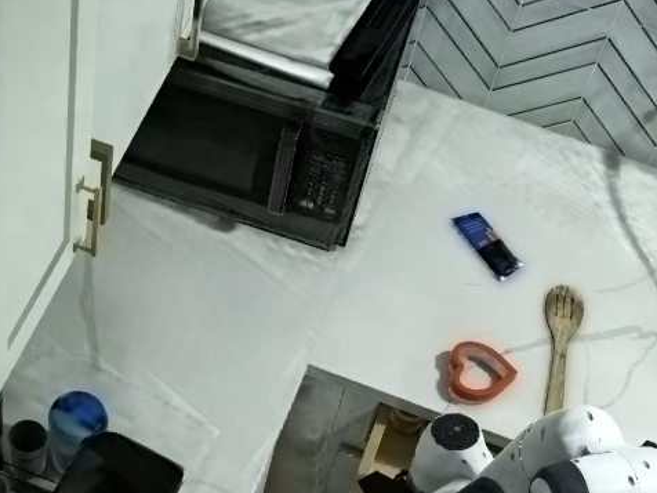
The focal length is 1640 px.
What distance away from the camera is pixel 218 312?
2.601 m

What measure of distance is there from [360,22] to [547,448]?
78.8 centimetres

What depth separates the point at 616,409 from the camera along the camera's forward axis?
2609mm

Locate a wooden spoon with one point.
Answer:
[554,403]

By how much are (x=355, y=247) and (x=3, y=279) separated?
958mm

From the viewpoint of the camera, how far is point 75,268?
260.9 centimetres

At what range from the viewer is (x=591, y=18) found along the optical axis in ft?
8.906

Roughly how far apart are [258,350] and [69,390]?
1.005 ft

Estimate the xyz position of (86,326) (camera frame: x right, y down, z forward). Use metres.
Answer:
(-0.379, 0.125, 2.547)

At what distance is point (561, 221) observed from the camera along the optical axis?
281.8 cm

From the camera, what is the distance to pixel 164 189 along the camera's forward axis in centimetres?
268.9

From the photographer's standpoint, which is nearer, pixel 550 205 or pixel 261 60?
pixel 261 60

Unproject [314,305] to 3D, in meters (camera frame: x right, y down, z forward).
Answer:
(-0.023, 0.095, 2.637)

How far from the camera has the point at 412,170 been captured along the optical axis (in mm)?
2835

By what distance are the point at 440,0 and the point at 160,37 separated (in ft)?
2.222

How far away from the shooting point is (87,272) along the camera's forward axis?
260.8 cm

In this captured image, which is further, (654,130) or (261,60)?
(654,130)
